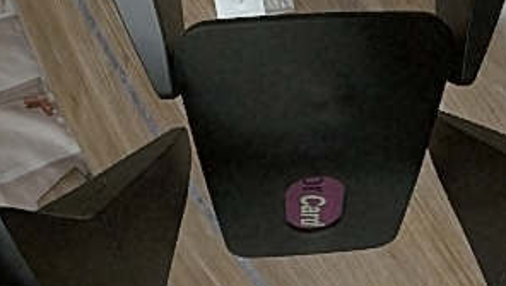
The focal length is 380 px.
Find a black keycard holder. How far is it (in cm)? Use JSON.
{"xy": [317, 91], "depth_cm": 8.7}
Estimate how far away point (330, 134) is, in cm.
9.7
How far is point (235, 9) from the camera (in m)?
0.329
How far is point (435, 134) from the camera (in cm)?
10.4
